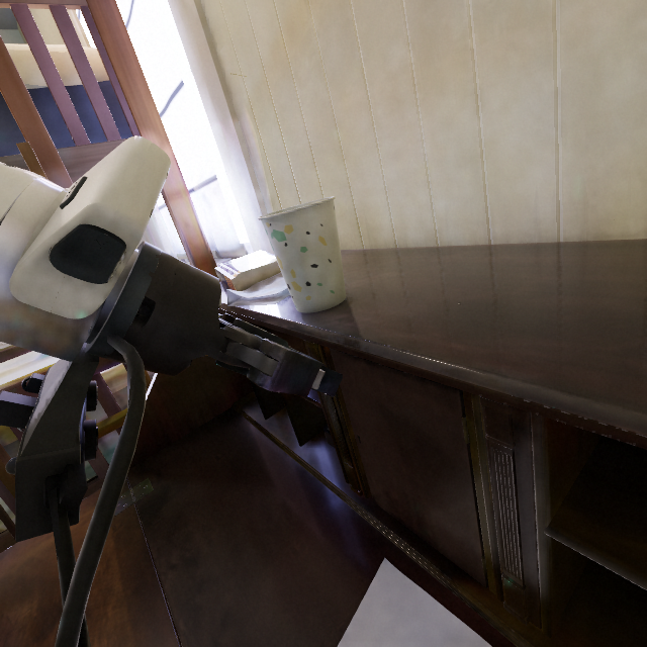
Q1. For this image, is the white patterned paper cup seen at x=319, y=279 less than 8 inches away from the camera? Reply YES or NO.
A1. NO

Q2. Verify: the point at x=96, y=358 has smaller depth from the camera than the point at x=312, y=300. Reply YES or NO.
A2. YES

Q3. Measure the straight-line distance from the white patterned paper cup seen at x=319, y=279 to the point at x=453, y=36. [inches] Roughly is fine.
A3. Best guess: 13 inches.

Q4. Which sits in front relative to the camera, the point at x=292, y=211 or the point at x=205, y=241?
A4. It's the point at x=292, y=211.

